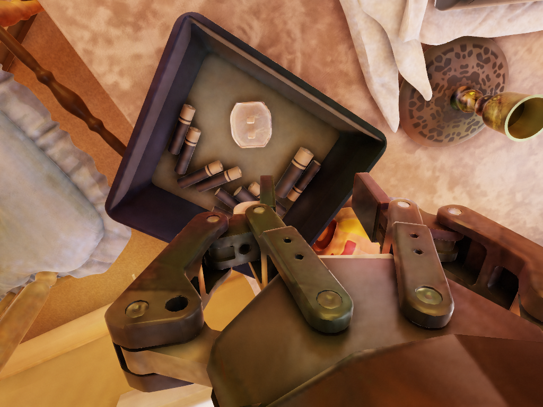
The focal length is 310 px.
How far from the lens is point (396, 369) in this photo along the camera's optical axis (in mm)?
40

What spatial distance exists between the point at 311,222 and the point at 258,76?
0.438 feet

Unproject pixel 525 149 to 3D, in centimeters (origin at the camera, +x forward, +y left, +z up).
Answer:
(30.0, -24.6, 5.2)

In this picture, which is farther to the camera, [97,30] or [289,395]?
[97,30]

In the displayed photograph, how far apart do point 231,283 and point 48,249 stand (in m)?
0.539

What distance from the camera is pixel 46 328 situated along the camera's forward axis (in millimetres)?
1182

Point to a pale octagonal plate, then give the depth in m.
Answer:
(254, 123), 0.270 m

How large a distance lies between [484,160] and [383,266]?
278mm

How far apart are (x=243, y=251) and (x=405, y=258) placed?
2.46 inches

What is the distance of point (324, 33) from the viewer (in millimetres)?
244

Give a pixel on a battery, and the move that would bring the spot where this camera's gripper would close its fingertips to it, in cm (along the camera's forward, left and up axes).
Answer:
[191, 141], offset (9.3, 9.2, 4.5)

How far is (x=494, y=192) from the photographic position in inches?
12.65

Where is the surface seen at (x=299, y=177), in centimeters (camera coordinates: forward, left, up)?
(29.8, -2.7, 2.5)

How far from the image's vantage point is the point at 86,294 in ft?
3.646

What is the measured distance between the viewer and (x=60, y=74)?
76.7cm

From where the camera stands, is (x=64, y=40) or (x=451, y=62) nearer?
(x=451, y=62)

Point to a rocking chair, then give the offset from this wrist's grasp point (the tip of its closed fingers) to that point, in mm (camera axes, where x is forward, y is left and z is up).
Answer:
[9, 40], offset (341, 459, 264)

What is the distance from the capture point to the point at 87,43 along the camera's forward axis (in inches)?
9.43

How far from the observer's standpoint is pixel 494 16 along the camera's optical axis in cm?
22.9

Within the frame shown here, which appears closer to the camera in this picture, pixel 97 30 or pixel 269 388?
pixel 269 388
